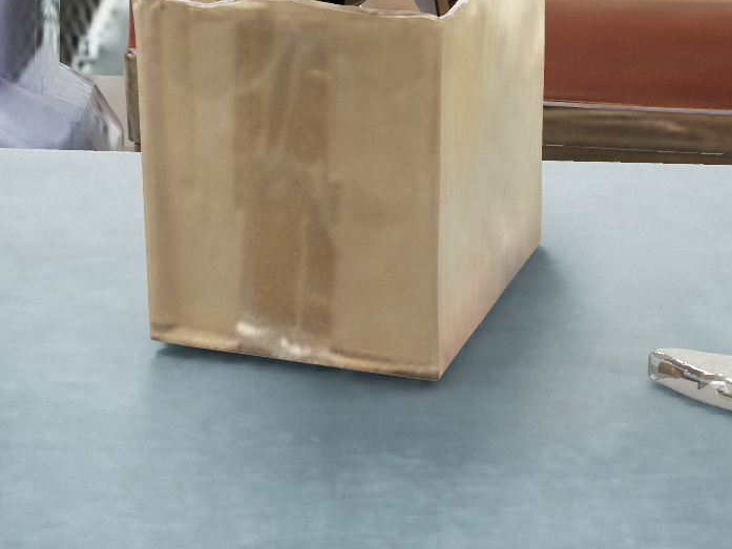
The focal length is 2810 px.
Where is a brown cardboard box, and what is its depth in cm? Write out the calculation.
Pixel: (400, 166)
Edges: (337, 4), (337, 367)
Apparent size = 367 − 4 = 363 px
True size ≈ 15.6 cm
Depth = focal length × true size ÷ apparent size = 2810 × 15.6 ÷ 363 = 120.8 cm
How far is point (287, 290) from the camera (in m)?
1.185
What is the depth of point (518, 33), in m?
1.280
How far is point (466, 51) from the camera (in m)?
1.182
